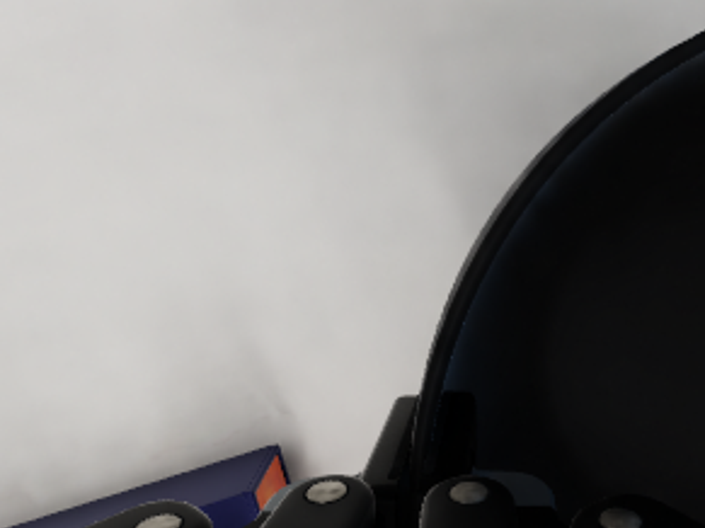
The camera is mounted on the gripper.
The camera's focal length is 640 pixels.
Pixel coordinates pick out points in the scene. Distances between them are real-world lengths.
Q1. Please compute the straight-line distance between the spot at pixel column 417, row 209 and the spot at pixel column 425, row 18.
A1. 2.4 in.

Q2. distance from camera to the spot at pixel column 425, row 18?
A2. 7.8 in.

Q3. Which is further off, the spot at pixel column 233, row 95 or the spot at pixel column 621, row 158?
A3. The spot at pixel column 233, row 95.

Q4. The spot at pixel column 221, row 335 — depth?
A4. 8.8 in.

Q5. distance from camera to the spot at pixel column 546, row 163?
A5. 3.5 in.

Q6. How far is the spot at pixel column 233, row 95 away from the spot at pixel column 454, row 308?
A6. 5.5 in.

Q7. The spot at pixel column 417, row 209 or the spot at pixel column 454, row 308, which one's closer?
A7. The spot at pixel column 454, row 308.

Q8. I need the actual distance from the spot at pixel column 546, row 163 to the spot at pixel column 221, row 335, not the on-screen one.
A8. 6.0 in.

